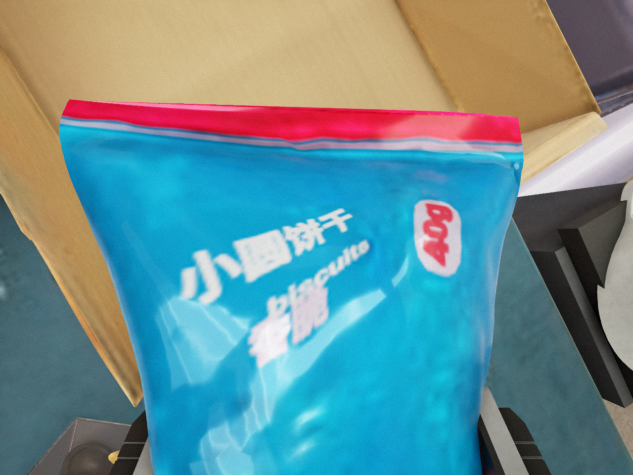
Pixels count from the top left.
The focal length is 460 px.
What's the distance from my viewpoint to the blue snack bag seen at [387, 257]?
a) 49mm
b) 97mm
b
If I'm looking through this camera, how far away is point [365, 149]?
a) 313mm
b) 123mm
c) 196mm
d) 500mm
b
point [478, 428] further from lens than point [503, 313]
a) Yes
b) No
b
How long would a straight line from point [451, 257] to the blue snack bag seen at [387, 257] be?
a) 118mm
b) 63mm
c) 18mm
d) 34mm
c
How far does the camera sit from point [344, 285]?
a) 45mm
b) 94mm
b
